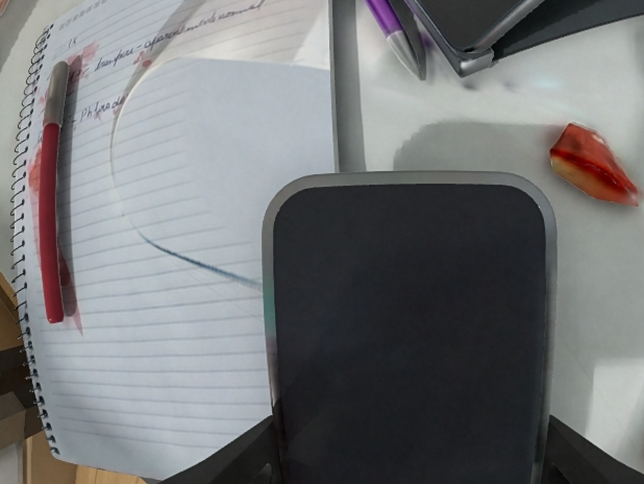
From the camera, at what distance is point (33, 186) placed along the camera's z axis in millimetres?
184

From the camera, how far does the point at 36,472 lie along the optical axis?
932 millimetres

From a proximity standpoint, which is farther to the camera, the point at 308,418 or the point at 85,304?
the point at 85,304

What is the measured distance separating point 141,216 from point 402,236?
126 millimetres

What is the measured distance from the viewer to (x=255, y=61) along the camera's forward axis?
15.1 cm

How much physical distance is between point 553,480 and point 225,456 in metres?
0.085

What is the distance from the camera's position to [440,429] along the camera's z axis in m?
0.087

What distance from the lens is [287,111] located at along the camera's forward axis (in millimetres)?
146

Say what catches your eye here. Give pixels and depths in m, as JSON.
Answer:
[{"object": "red cylinder", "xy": [55, 91], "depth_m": 0.170}, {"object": "black phone", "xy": [448, 284], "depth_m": 0.088}, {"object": "red tissue scrap", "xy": [576, 150], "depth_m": 0.125}]

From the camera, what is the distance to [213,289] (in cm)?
15.2

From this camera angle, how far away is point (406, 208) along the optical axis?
0.092 m

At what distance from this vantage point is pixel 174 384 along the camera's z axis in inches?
6.13

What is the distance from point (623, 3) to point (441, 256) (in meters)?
0.173

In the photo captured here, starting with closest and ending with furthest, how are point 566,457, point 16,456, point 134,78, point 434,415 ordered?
point 566,457 → point 434,415 → point 134,78 → point 16,456

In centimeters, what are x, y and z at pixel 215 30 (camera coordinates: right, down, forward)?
(-5.4, -9.9, 15.8)

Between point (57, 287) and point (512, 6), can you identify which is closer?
point (512, 6)

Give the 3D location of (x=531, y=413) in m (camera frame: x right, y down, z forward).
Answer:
(0.054, 0.045, 0.081)

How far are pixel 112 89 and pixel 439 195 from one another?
178 millimetres
